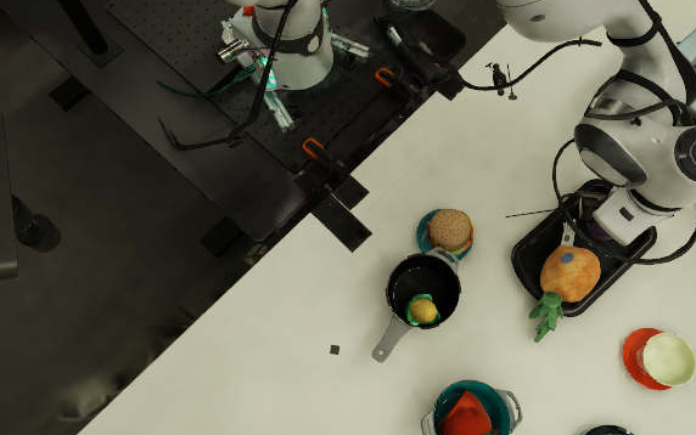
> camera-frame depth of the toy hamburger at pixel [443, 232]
About 1086 millimetres
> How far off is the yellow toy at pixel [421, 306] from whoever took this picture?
About 1034 millimetres
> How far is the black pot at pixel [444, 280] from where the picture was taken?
About 1111 millimetres
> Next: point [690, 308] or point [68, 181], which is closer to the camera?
Point [690, 308]
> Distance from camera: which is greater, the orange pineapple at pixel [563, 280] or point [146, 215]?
Point [146, 215]
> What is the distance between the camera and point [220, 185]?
About 1241 millimetres
